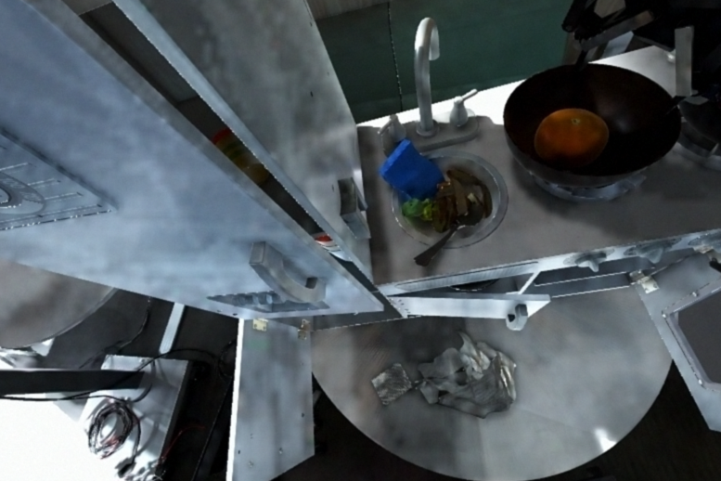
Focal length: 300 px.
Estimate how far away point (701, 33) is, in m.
0.217
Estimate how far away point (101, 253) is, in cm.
23.8
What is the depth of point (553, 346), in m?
0.687
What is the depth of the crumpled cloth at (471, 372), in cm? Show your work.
Physical size ≈ 16.0 cm
Endpoints: (451, 408), (487, 345)
Size in the image = sqrt((487 - 451)^2 + (408 - 345)^2) = 73 px
Distance = focal length * physical size / size in the image = 300 * 16.0 / 73 = 65.8 cm
